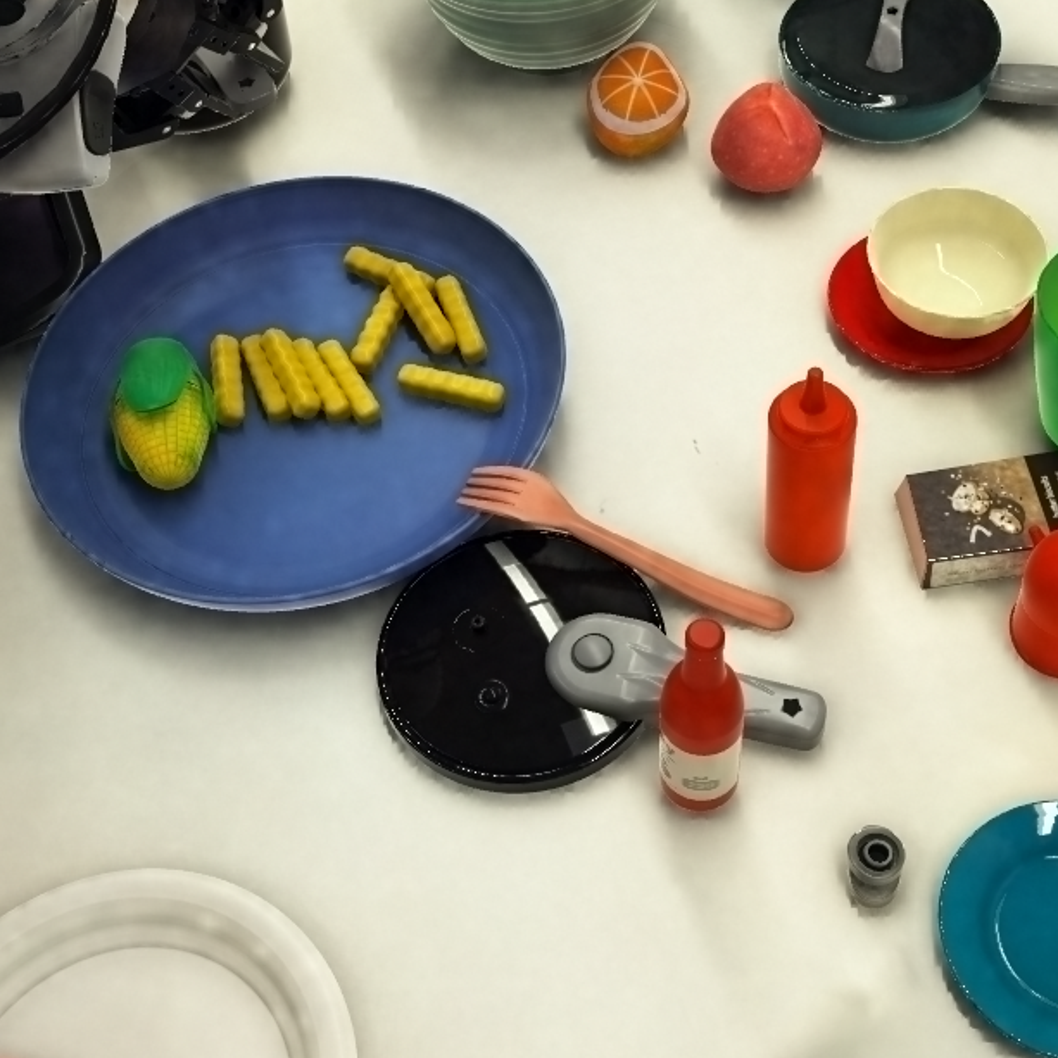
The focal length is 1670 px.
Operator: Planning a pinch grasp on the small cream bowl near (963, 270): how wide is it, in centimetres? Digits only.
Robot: 7.9
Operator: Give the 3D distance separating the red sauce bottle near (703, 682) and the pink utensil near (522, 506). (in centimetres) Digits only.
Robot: 14.0
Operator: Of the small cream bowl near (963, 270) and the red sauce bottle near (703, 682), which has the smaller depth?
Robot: red sauce bottle
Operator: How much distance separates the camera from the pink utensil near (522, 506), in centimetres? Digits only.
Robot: 69.5
